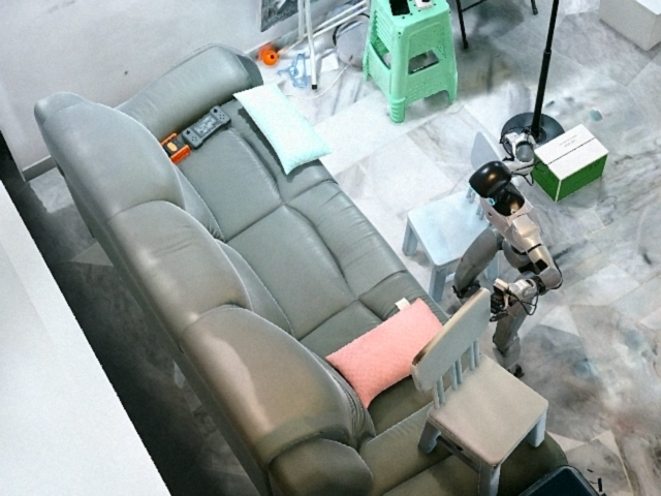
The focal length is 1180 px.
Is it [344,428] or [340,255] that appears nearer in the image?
[344,428]

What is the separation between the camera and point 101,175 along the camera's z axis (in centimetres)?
433.2

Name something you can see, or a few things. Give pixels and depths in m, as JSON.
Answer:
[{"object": "mint pillow", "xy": [296, 131], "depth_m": 4.966}, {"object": "remote control", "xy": [198, 140], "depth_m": 5.047}, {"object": "pink pillow", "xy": [380, 370], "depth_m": 4.341}, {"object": "green stool", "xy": [420, 25], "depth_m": 5.208}]

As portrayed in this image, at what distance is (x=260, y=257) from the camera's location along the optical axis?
4764 millimetres

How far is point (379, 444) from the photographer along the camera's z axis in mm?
4158

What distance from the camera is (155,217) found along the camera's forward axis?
4255mm

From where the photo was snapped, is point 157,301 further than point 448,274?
No

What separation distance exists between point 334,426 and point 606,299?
1708 mm

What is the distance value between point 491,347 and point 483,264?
1.875ft

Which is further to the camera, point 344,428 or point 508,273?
point 508,273

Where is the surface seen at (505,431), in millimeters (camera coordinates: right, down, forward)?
(569, 596, 3820)

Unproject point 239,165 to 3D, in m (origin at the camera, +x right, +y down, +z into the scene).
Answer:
(-0.388, -0.349, 4.991)

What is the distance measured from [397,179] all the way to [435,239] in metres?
0.616

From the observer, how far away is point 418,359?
11.704 feet

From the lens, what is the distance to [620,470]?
15.296 ft

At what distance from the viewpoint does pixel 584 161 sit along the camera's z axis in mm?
5240

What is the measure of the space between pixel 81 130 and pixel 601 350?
2.315 metres

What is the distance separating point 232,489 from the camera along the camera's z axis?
469.2cm
